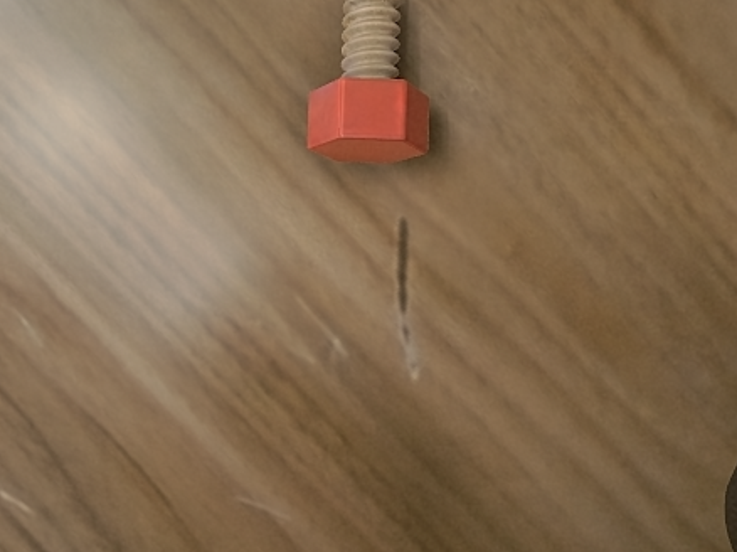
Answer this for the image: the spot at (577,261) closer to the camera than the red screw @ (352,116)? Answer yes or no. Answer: no
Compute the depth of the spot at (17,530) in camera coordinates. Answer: around 19.7 cm
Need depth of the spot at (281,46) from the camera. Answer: around 18.4 cm
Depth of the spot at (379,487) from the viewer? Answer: around 20.2 cm
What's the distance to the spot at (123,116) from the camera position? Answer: around 18.4 cm
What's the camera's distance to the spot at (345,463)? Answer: around 20.0 cm
